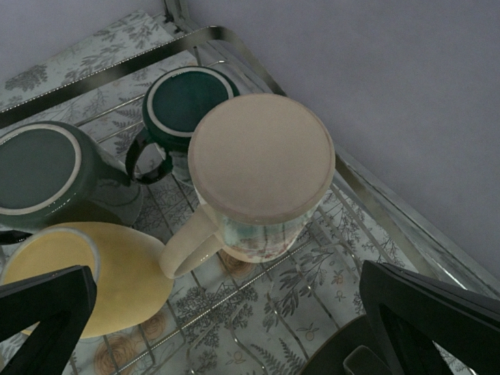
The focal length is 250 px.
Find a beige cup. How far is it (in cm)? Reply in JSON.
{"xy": [248, 174], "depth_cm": 12.0}
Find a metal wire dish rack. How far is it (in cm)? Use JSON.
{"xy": [118, 73], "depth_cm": 21.5}
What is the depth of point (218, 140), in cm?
12.6
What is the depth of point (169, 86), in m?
0.205
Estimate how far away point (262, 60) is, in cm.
36.9
